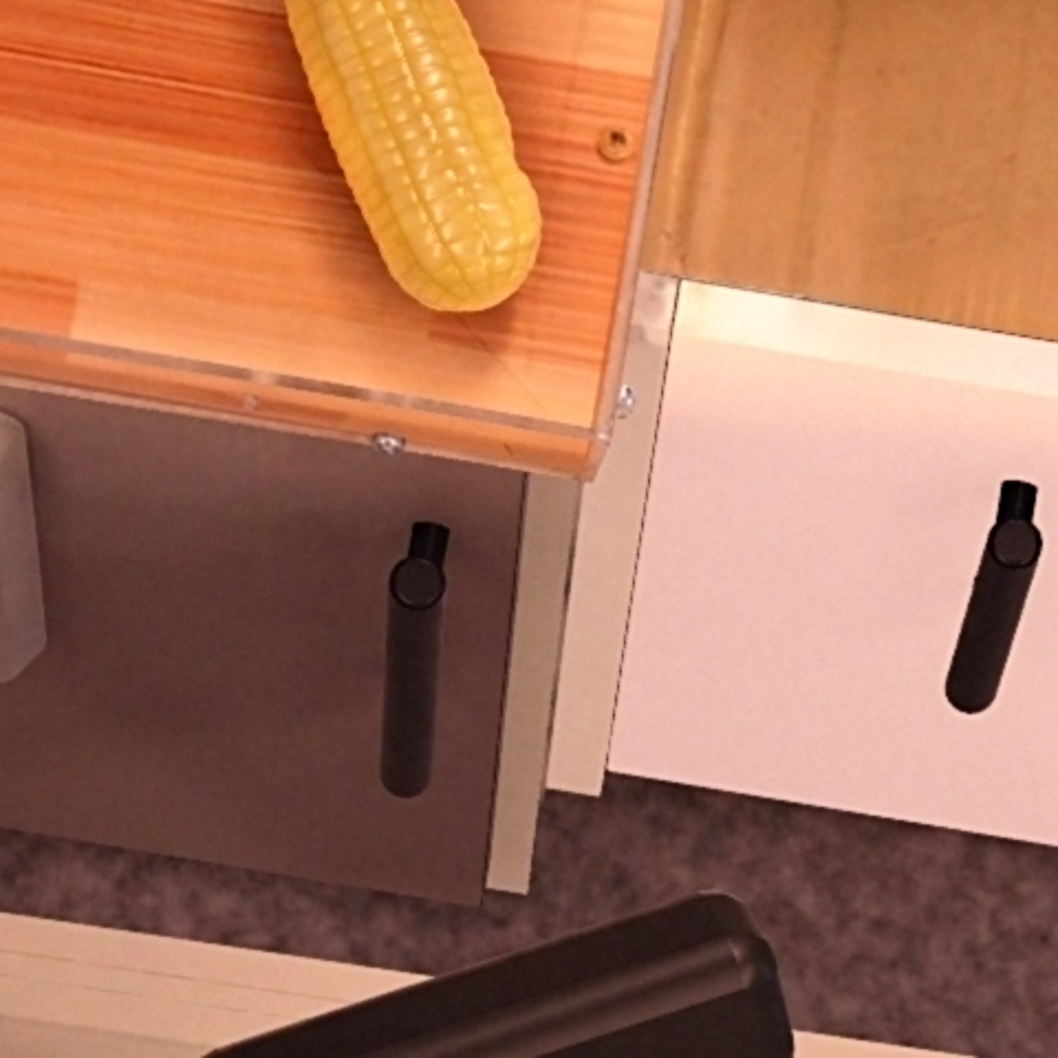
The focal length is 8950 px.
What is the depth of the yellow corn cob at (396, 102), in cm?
175.9
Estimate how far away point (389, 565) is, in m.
1.935
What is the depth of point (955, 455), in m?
1.931
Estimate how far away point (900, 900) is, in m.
2.273
